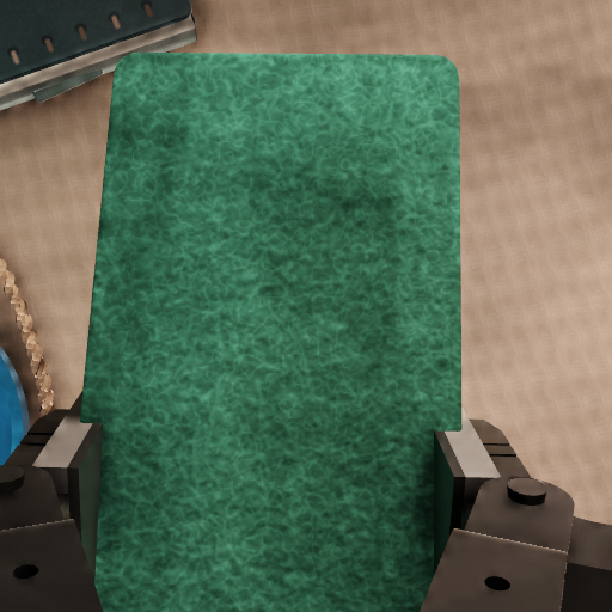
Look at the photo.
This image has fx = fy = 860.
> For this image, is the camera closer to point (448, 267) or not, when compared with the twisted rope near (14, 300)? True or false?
True.
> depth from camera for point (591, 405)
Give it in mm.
303 mm.
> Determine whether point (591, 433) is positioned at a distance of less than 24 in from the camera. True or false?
True.
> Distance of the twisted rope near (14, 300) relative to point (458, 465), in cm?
21.1 cm.
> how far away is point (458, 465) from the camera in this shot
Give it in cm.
12.4 cm.
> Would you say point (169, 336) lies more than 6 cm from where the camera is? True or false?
True.
